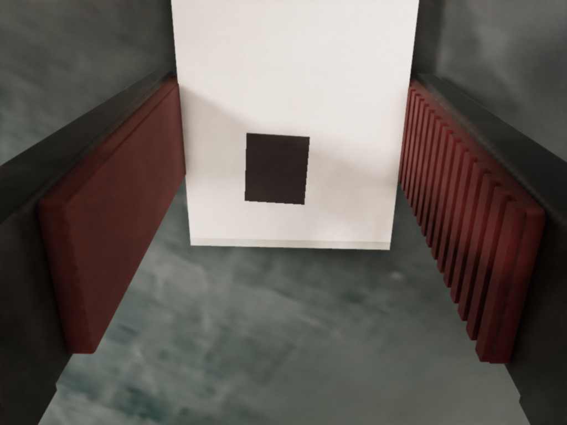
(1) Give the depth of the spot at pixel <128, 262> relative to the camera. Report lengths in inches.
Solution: 3.1 in
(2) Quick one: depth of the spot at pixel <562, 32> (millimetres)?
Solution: 130 mm
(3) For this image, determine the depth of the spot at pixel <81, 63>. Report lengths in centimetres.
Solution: 13.5 cm
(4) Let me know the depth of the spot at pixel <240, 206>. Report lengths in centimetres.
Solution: 12.4 cm
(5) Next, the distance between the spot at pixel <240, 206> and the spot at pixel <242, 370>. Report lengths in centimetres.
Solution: 8.1 cm
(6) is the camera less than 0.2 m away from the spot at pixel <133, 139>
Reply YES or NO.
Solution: YES
